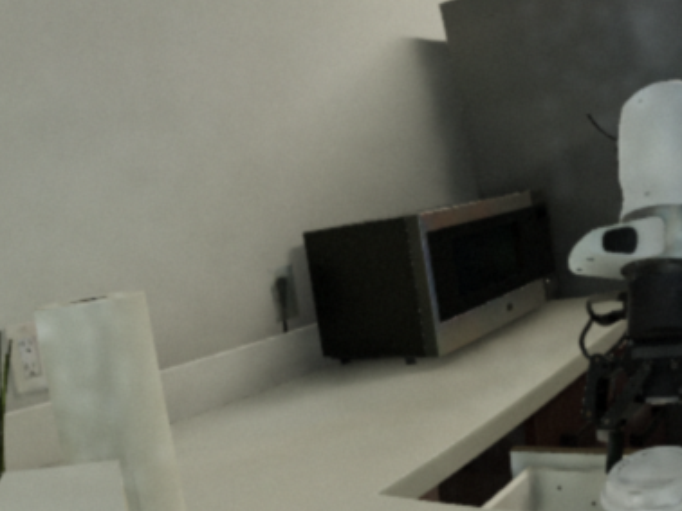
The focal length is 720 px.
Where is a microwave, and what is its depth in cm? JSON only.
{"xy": [484, 284], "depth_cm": 145.7}
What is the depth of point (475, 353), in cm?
138.0
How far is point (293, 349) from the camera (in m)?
1.49
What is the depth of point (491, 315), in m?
1.46
